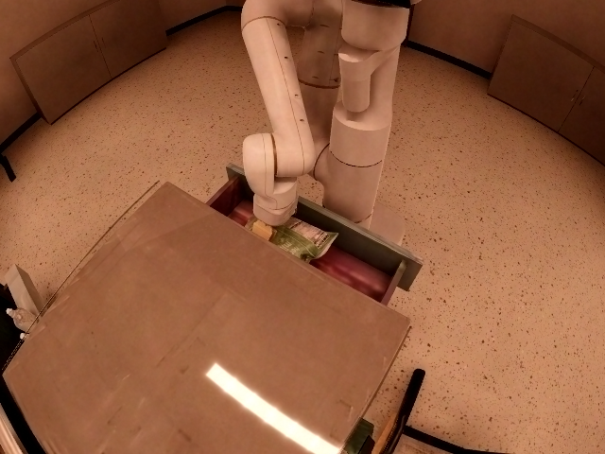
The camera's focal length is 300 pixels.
| the point at column 130, row 339 range from camera | 462 mm. |
| the point at column 268, row 320 depth value | 493 mm. |
| dist the point at column 130, row 339 to the point at column 228, row 417 | 225 mm. |
| depth at the point at column 460, row 183 | 1846 mm. |
| distance camera to the point at column 456, row 393 | 1128 mm. |
| the point at column 228, row 417 z-depth | 398 mm. |
| the point at column 209, row 268 compared to the point at column 505, row 211, nearer | The point at column 209, row 268. |
